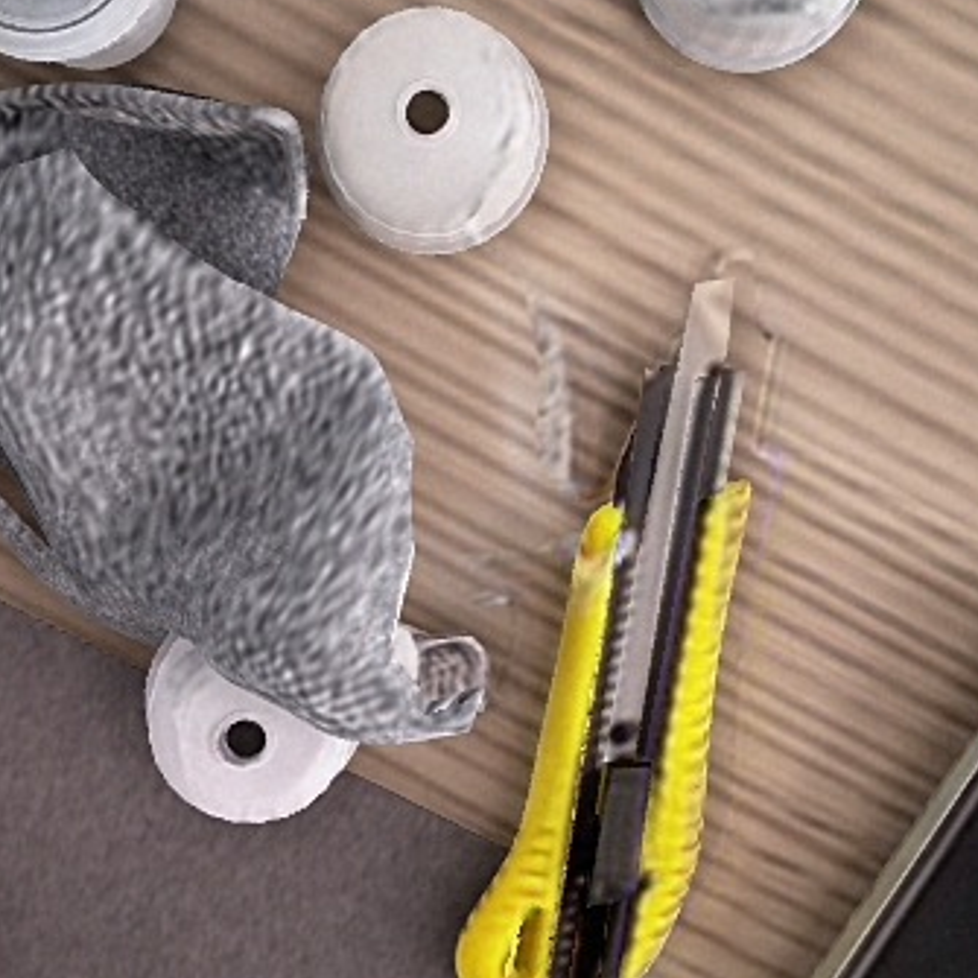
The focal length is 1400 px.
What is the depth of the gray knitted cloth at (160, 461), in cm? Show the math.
Physical size ≈ 13.2 cm
Edge pixels: (25, 87), (242, 688)
Apparent size = √((242 − 25)² + (688 − 87)²) = 639 px
Depth = focal length × physical size ÷ apparent size = 1400 × 13.2 ÷ 639 = 28.9 cm
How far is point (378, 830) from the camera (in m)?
0.328
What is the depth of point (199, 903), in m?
0.333
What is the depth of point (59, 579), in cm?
30.7
